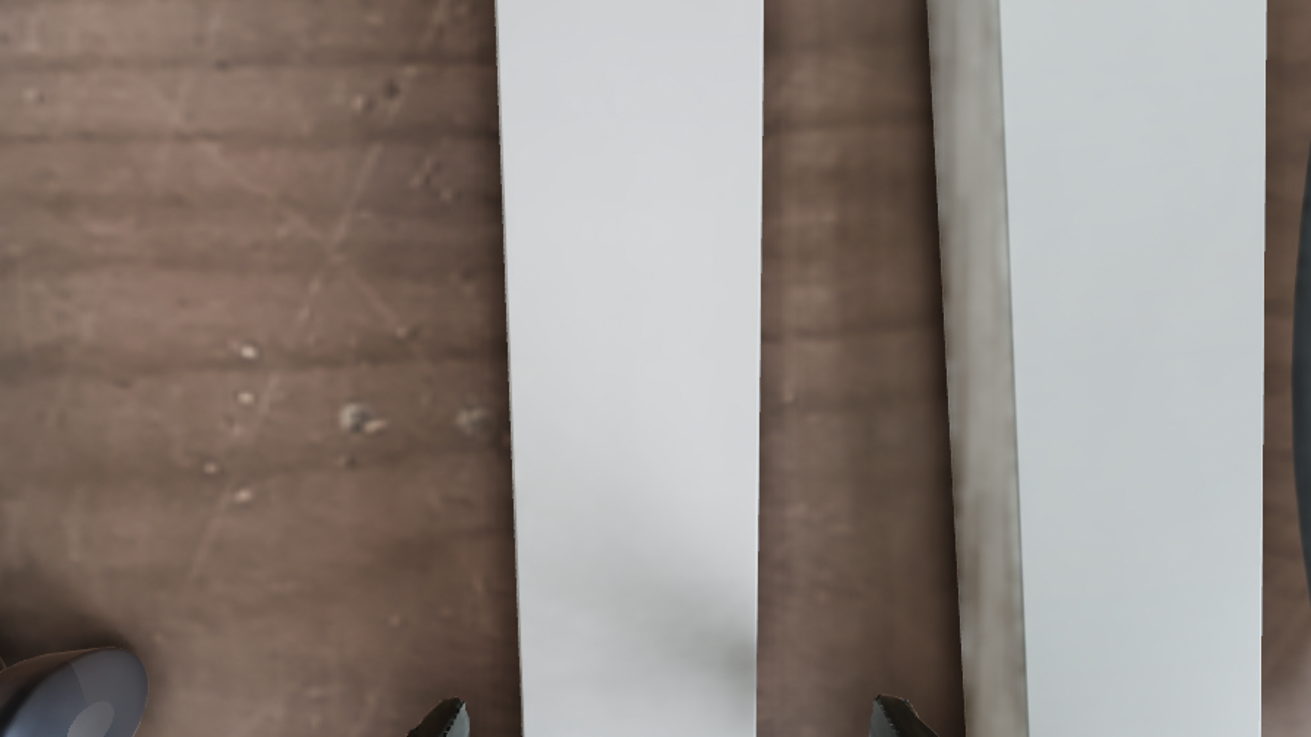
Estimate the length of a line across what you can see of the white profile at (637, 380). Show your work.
Real size ≈ 4.1 cm
Opposite edges: (509, 380), (759, 380)
Apparent size = 759 - 509 = 250 px
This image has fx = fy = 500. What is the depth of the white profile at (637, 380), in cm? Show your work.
Depth = focal length × real size / apparent size = 500 × 4.1 / 250 = 8.2 cm
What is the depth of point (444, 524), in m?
0.104
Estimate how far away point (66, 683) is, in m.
0.091
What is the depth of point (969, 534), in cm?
9.8
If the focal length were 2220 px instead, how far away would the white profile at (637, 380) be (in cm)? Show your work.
Depth = focal length × real size / apparent size = 2220 × 4.1 / 250 = 36.4 cm
